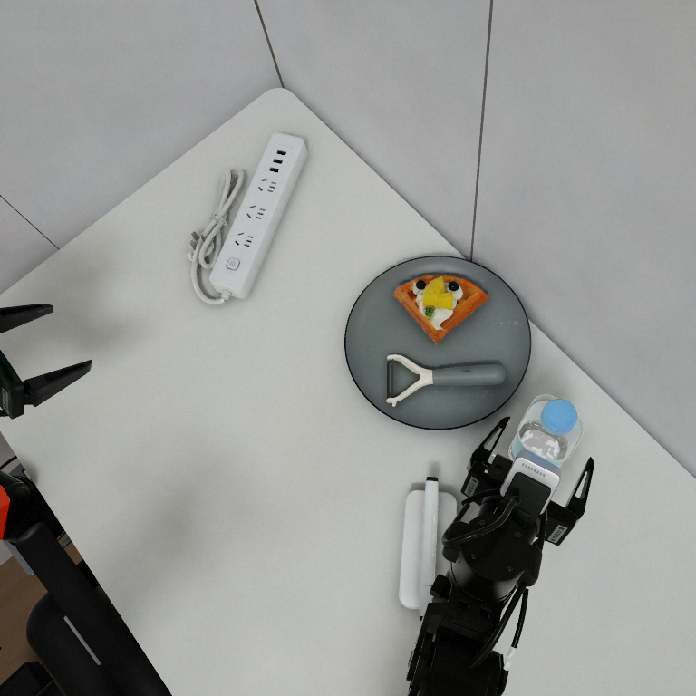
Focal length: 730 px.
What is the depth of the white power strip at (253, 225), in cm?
102.4
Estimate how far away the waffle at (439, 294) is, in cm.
90.0
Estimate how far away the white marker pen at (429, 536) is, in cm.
76.6
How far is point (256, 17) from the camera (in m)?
0.950
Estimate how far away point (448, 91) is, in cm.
67.9
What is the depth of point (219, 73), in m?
0.980
